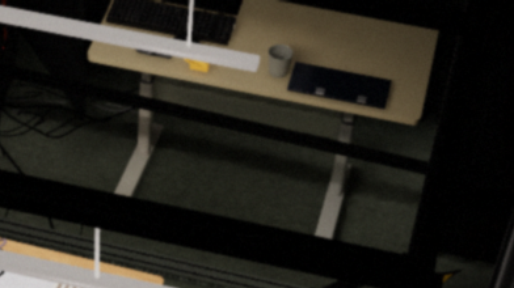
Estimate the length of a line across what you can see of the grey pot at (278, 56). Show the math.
Actual span ≈ 11.6 cm
Edge pixels: (281, 44), (281, 78)
Span in the image = 78 − 44 = 34 px
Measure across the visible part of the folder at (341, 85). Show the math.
Actual span ≈ 33.1 cm
Edge pixels: (291, 75), (387, 94)
Span in the image = √((387 − 291)² + (94 − 75)²) = 98 px
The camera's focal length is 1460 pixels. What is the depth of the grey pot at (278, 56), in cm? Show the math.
Depth = focal length × actual span ÷ span in the image = 1460 × 11.6 ÷ 34 = 498.1 cm
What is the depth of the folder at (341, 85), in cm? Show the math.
Depth = focal length × actual span ÷ span in the image = 1460 × 33.1 ÷ 98 = 493.1 cm
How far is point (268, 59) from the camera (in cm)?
503.4
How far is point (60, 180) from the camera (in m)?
5.708
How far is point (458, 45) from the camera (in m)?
4.298
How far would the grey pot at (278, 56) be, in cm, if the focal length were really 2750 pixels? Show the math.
Depth = focal length × actual span ÷ span in the image = 2750 × 11.6 ÷ 34 = 938.2 cm
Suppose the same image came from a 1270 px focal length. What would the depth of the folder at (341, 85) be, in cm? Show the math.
Depth = focal length × actual span ÷ span in the image = 1270 × 33.1 ÷ 98 = 428.9 cm
